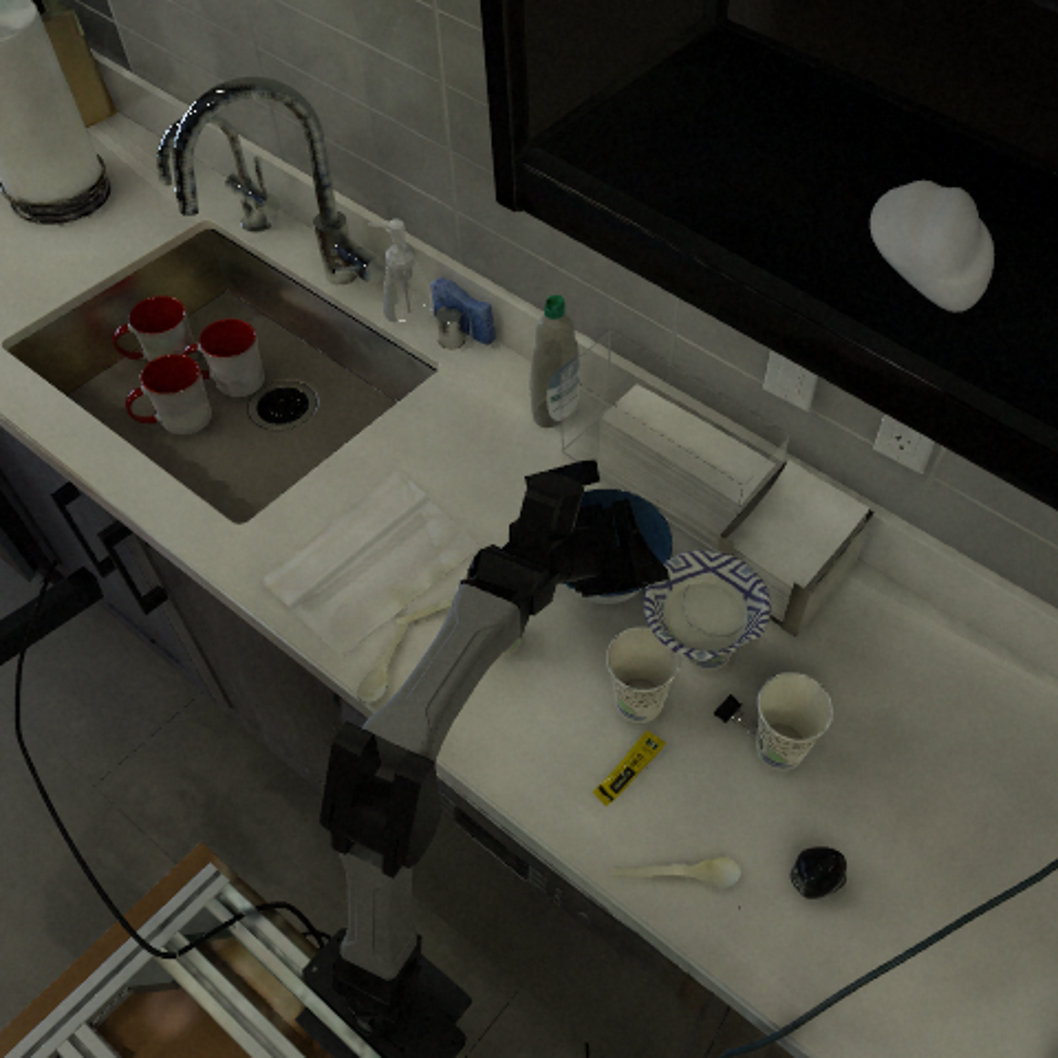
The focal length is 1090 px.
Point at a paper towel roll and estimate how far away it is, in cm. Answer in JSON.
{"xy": [38, 166], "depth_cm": 178.3}
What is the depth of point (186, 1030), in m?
1.25
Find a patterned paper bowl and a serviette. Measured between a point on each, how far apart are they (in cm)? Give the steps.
Patterned paper bowl: at (724, 607), depth ≈ 133.8 cm
Serviette: at (799, 549), depth ≈ 142.7 cm
Offset across the image ≈ 12.6 cm
Depth offset = 142.7 − 133.8 = 8.9 cm
Total distance = √(offset across the image² + depth offset²) = √(12.6² + 8.9²) = 15.4 cm
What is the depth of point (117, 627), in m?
2.39
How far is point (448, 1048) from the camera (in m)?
1.21
